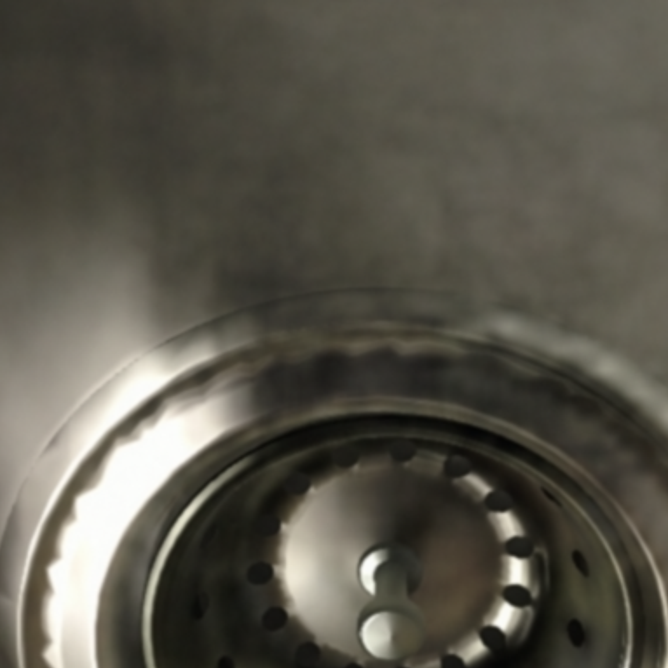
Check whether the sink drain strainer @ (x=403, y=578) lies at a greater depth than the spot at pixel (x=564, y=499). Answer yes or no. yes
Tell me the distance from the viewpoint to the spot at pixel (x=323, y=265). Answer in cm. 7.7 centimetres
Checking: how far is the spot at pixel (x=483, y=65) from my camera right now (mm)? 71 millimetres
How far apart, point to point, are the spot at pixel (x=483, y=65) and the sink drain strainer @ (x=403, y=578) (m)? 0.089 metres
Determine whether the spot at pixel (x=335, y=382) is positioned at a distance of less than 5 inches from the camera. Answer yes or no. yes
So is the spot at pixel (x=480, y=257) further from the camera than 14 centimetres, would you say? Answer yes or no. no
